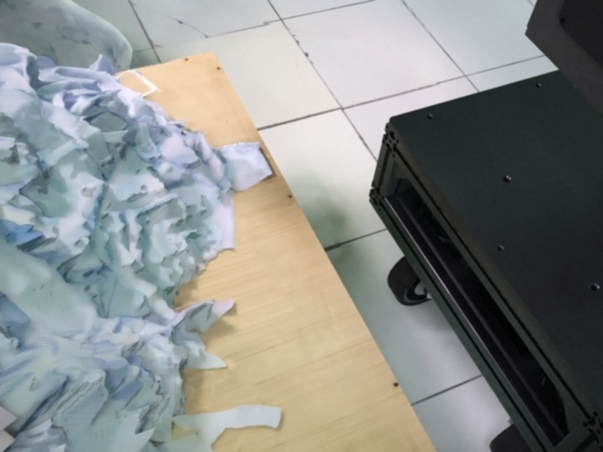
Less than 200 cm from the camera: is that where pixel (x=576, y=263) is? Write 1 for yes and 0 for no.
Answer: 1
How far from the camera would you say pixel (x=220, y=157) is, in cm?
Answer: 102.0 cm
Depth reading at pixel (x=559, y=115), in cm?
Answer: 104.2 cm
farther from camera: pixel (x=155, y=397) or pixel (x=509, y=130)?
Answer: pixel (x=509, y=130)
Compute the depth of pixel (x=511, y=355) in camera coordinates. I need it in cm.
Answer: 94.4 cm
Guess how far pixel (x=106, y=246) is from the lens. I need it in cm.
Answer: 82.2 cm
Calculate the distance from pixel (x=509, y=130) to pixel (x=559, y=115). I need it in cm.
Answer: 9.1 cm
